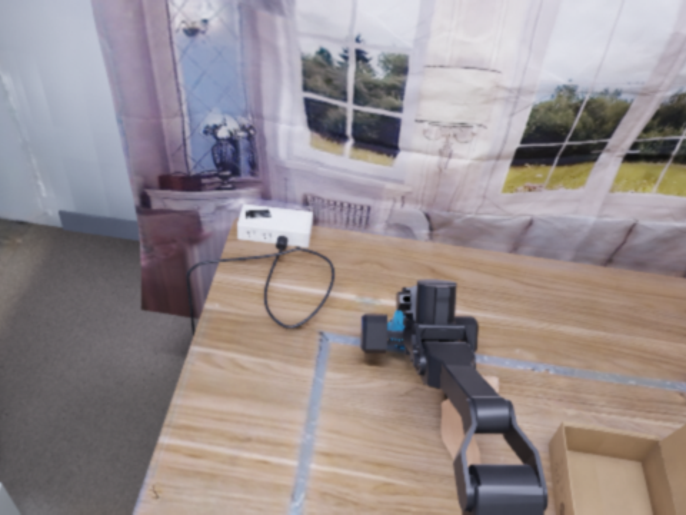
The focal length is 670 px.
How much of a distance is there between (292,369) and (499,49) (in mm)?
592

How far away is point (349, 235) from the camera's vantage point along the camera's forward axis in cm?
135.5

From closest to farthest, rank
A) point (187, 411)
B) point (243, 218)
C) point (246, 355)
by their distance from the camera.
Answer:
point (187, 411), point (246, 355), point (243, 218)

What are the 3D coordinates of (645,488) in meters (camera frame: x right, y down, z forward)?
(0.449, 0.344, 1.040)

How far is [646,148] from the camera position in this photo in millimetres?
1155

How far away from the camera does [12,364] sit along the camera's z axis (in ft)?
6.71

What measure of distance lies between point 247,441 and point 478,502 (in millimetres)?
449

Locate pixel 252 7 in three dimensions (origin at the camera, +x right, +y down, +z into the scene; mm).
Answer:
(-138, -378, 1015)

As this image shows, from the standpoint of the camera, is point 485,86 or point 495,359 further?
point 495,359

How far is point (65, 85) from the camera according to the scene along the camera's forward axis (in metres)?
2.01

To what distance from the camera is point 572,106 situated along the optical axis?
3.450 feet

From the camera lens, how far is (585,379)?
3.834 ft

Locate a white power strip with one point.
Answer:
(299, 235)

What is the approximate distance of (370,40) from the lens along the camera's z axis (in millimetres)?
987

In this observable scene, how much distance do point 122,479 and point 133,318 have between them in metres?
0.57

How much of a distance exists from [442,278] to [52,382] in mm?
1342

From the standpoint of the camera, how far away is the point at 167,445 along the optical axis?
39.66 inches

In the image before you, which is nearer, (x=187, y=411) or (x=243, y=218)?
(x=187, y=411)
